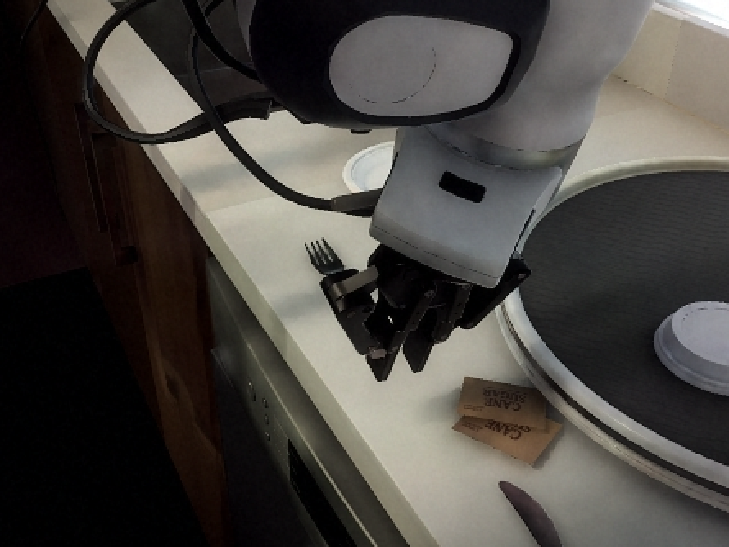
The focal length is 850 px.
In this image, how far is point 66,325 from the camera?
81.35 inches

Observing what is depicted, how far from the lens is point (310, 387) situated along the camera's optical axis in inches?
26.07

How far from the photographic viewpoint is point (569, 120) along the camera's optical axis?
1.239 ft

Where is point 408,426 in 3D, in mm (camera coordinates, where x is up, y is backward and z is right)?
(-106, -591, 31)

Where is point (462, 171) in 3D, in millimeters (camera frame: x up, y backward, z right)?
(46, -385, 44)

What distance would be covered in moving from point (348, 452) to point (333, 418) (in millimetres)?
28

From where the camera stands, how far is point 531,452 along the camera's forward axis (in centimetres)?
56.3

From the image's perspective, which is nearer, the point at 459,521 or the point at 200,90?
the point at 200,90

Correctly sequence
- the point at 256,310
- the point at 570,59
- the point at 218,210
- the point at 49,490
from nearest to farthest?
the point at 570,59
the point at 256,310
the point at 218,210
the point at 49,490

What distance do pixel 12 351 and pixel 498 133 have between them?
1.85 metres

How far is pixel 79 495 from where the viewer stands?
1638 millimetres

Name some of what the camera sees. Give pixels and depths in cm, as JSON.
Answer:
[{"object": "brown sugar packet", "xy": [482, 392], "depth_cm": 60.9}, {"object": "dark plastic knife", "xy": [529, 516], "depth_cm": 52.4}, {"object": "black plastic fork", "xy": [338, 261], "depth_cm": 75.0}]

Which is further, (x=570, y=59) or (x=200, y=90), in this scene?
(x=200, y=90)

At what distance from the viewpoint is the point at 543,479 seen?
0.55 metres

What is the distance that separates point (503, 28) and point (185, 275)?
2.485 feet

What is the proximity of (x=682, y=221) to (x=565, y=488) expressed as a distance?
32.8 cm

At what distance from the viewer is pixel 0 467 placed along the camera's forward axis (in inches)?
66.71

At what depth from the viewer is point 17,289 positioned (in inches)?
86.09
